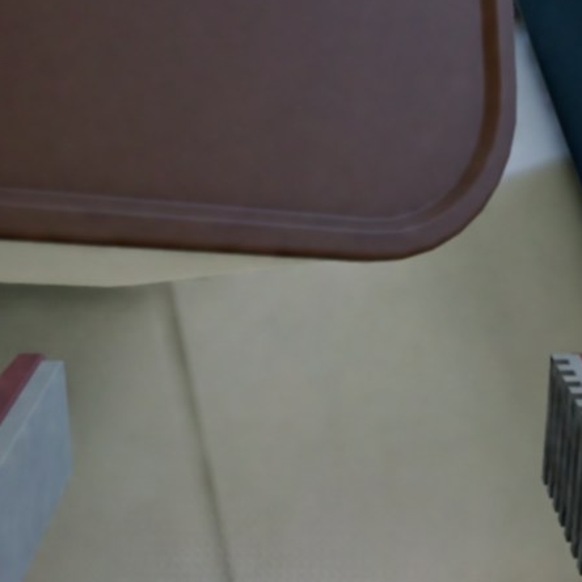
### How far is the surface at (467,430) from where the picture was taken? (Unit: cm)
Its depth is about 41.9 centimetres.

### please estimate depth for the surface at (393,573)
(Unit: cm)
It's about 39.5 centimetres away.

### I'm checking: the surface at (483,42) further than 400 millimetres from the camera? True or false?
false

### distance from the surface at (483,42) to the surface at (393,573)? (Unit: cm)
Around 21.3 centimetres, point to point.

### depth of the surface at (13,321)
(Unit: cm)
About 33.8 centimetres from the camera.

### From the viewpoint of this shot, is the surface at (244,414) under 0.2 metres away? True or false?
false

